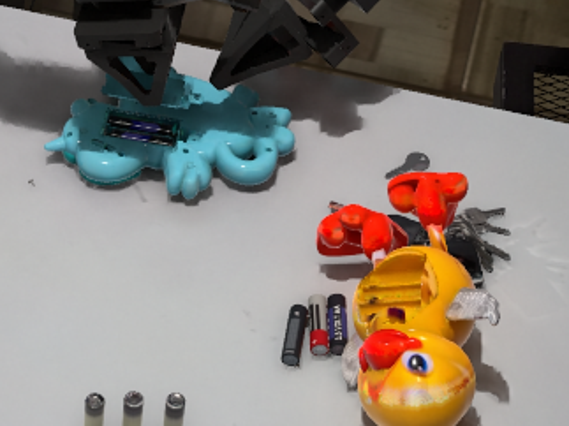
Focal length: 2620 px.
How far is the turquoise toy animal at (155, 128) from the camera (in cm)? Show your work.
Real span ~ 17.2 cm
Edge pixels: (72, 116), (292, 150)
Apparent span = sqrt((292 - 72)**2 + (150 - 116)**2) = 223 px
Distance = focal length * real span / apparent span = 2620 * 17.2 / 223 = 202.1 cm
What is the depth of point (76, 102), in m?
2.041
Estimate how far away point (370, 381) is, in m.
1.831
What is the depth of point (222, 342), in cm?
191.1
